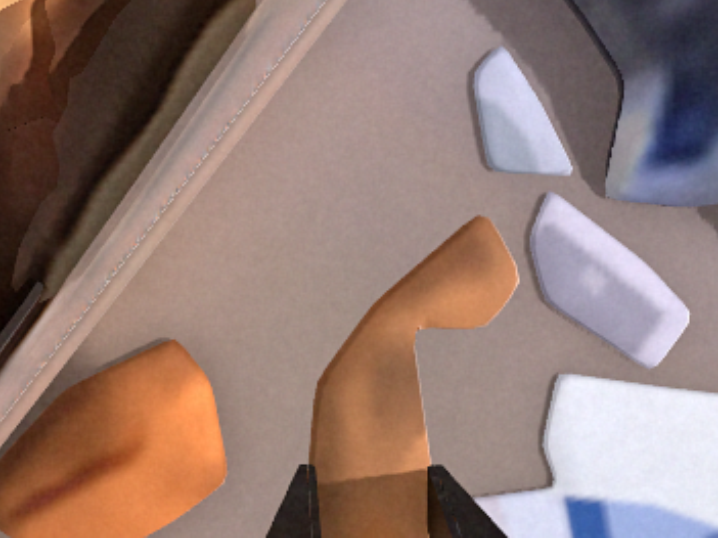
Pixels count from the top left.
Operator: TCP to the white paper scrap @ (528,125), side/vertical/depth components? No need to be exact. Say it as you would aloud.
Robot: right by four centimetres, up by four centimetres, forward by seven centimetres
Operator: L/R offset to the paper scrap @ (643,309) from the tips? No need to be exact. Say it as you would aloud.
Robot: right by six centimetres
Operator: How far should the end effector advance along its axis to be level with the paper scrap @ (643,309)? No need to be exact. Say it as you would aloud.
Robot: seven centimetres
